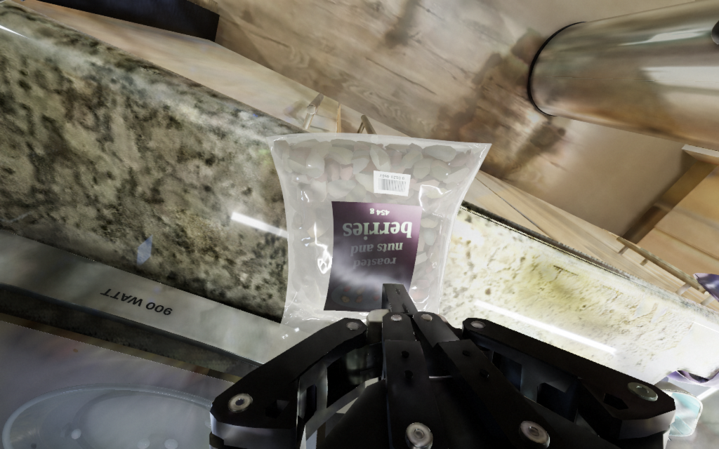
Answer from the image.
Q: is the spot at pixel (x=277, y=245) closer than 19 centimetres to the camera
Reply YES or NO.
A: NO
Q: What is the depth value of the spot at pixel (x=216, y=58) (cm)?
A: 58.2 centimetres
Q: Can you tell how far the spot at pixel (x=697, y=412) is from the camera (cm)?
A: 60.7 centimetres
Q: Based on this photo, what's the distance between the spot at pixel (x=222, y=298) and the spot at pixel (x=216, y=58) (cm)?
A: 52.3 centimetres
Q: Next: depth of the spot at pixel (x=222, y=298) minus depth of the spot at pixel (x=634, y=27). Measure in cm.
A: -37.6 centimetres
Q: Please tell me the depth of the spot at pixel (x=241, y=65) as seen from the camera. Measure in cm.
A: 65.7 centimetres
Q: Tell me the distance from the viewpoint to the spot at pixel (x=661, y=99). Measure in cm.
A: 59.8 centimetres
